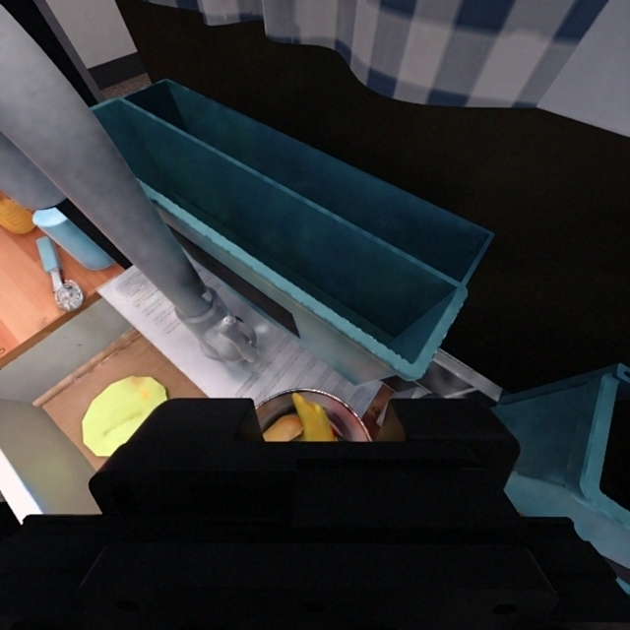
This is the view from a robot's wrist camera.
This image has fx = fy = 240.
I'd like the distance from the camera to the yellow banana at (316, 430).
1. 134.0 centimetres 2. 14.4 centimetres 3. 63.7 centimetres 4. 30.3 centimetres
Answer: 2
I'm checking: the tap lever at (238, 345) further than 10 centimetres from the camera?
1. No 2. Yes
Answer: 2
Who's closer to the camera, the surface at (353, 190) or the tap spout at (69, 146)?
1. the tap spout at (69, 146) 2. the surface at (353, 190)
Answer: 1
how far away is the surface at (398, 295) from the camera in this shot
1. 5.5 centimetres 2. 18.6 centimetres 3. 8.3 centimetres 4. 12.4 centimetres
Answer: 4
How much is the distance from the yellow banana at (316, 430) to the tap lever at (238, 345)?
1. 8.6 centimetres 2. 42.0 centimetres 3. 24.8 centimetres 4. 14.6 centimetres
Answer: 1
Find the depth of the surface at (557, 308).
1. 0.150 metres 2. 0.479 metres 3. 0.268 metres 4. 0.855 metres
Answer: 1
